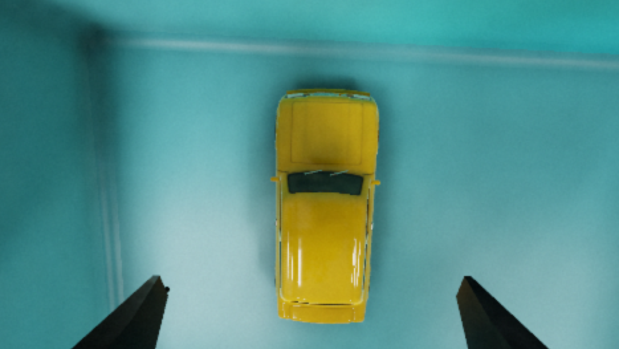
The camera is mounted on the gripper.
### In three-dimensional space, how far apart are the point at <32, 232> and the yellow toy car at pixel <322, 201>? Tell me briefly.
Approximately 119 millimetres.

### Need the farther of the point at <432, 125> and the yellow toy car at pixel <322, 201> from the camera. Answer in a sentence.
The point at <432, 125> is further away.

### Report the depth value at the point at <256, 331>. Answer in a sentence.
The point at <256, 331> sits about 181 millimetres away.

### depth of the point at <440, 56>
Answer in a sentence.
It's roughly 149 millimetres from the lens.

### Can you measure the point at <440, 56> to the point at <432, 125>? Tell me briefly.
Looks like 31 millimetres.

